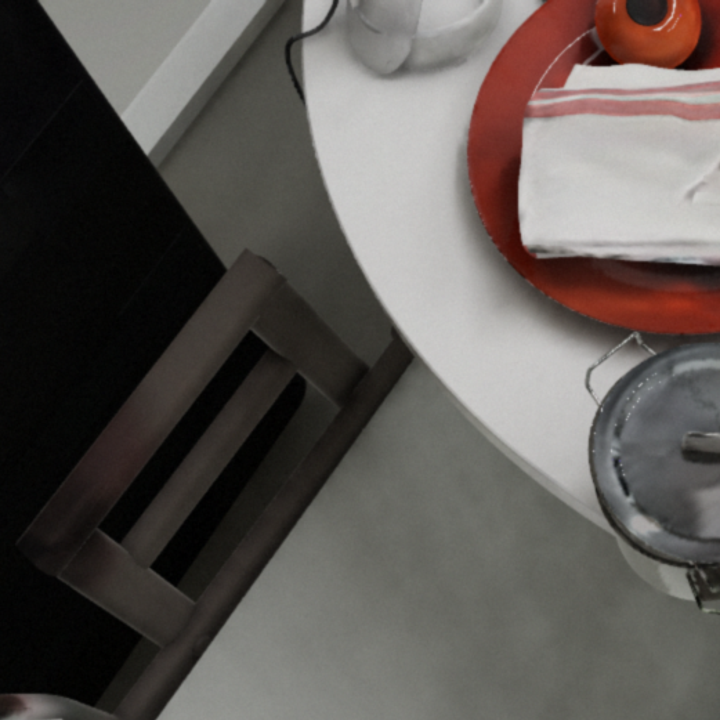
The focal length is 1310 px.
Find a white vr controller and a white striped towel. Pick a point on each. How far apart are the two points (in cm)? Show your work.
White vr controller: at (395, 24), depth ≈ 78.8 cm
White striped towel: at (701, 194), depth ≈ 66.2 cm
Offset in the image plane ≈ 20.5 cm
Depth offset = 78.8 - 66.2 = 12.6 cm
Straight-line distance = √(offset in the image plane² + depth offset²) = √(20.5² + 12.6²) = 24.1 cm
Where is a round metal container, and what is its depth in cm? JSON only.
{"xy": [593, 476], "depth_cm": 58.0}
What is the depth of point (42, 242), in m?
1.073
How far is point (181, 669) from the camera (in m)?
1.069
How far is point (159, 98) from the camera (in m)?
1.775
